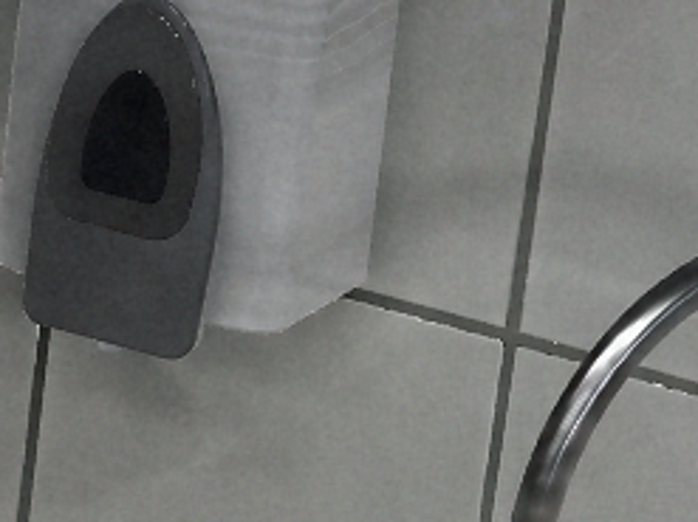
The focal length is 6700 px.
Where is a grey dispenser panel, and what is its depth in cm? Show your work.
Position in the image: (131, 119)
Opposite edges: (42, 160), (222, 189)
Apparent size = sqrt((222 - 42)^2 + (189 - 160)^2) = 182 px
Real size: about 7.5 cm
Distance from the camera = focal length * real size / apparent size = 6700 * 7.5 / 182 = 276.1 cm
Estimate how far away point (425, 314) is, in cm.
270.4
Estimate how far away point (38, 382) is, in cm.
277.4
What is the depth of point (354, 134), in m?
2.65
